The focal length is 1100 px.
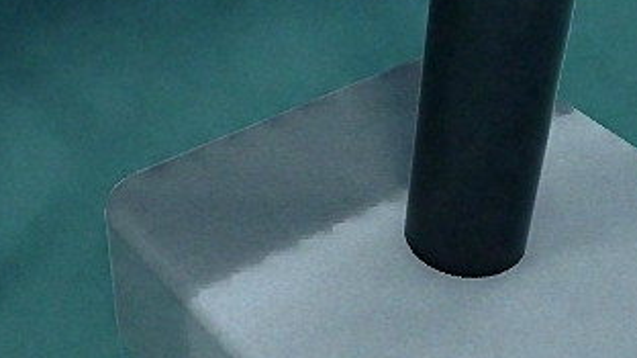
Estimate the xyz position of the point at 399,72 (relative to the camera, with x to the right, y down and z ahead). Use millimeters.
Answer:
(103, -135, 1388)

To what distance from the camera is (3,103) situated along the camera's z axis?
1743 millimetres

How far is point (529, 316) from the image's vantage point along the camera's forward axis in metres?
1.066

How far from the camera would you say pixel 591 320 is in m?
1.064

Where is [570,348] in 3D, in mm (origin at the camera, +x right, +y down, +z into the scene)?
(239, 160, 1034)

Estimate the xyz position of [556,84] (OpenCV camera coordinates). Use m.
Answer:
(0.218, -0.086, 0.992)

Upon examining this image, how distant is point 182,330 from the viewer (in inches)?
43.74

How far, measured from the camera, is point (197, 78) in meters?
1.816

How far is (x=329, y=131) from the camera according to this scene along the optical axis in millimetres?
1285

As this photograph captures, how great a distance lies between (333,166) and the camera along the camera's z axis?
1.235 m

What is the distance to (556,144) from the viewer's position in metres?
1.282

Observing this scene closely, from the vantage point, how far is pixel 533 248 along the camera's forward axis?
1.141m
